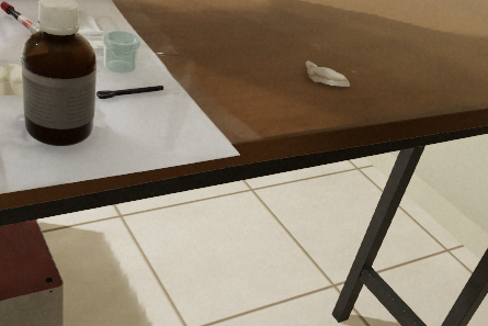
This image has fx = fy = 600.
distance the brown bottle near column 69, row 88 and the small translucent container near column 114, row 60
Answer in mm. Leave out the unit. 148
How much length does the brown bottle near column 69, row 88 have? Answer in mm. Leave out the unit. 83
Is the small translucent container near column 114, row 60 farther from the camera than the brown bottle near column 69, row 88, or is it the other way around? small translucent container
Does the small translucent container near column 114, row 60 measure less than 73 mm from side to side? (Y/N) Y.
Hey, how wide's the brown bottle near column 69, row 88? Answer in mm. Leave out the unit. 53
